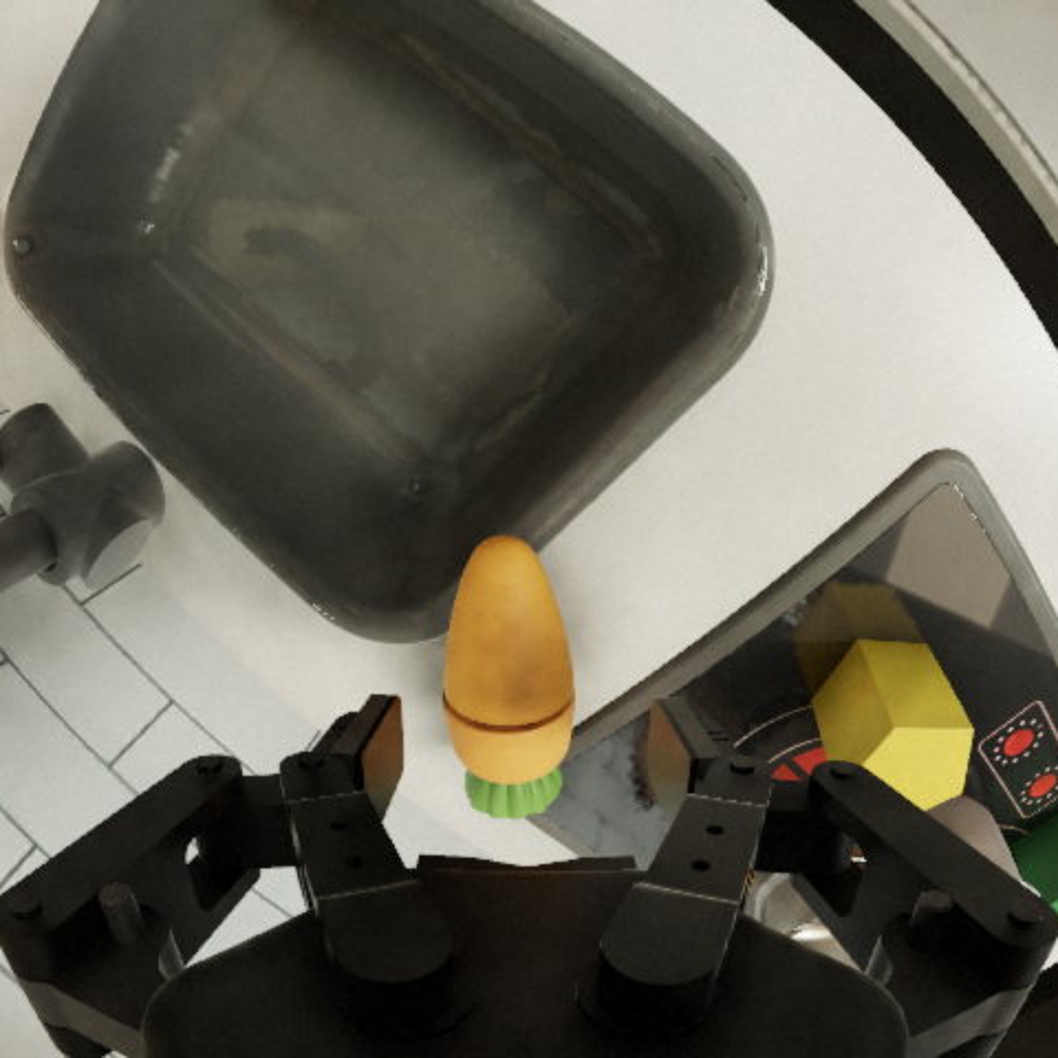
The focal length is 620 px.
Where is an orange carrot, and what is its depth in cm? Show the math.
Location: (499, 657)
Edges: (508, 536), (508, 725)
Size in pixels = 725 - 536 = 189 px
Real size ≈ 4.8 cm
Distance = focal length * real size / size in pixels = 620 * 4.8 / 189 = 15.7 cm
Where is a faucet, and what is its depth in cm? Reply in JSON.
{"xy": [95, 501], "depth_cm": 16.4}
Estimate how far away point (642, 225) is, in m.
0.183
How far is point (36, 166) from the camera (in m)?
0.148
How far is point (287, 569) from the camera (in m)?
0.189
